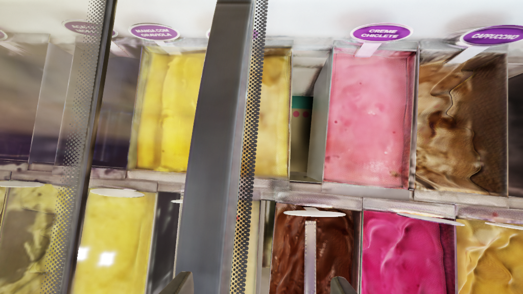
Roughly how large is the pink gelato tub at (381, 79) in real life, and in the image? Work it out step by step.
True size ~ 22.4 cm
Opposite edges: (357, 196), (371, 23)
Size in pixels = sqrt((371 - 357)**2 + (196 - 23)**2) = 174 px
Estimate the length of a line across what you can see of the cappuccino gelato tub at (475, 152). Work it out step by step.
True size ~ 22.2 cm
Opposite edges: (456, 204), (470, 30)
Size in pixels = sqrt((470 - 456)**2 + (204 - 30)**2) = 175 px
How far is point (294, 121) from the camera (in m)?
0.556
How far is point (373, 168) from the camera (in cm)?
30.7
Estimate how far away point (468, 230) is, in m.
0.287
